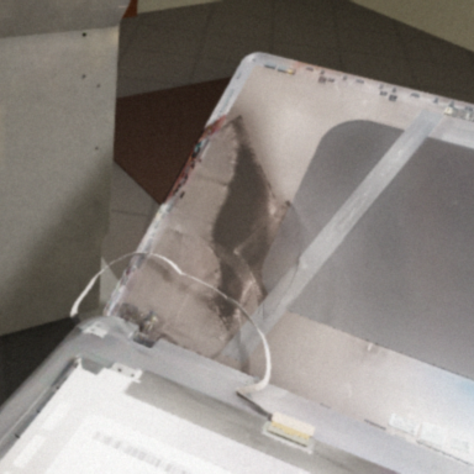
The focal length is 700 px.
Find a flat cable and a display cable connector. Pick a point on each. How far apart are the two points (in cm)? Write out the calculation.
Flat cable: pixel (241, 391), depth ≈ 38.5 cm
Display cable connector: pixel (289, 428), depth ≈ 36.6 cm
Gap across the image ≈ 2.7 cm
Depth gap = 38.5 - 36.6 = 1.9 cm
Distance = sqrt(gap across the image^2 + depth gap^2) = sqrt(2.7^2 + 1.9^2) = 3.3 cm
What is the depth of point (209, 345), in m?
0.429
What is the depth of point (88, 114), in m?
0.763
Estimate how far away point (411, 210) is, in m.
0.454
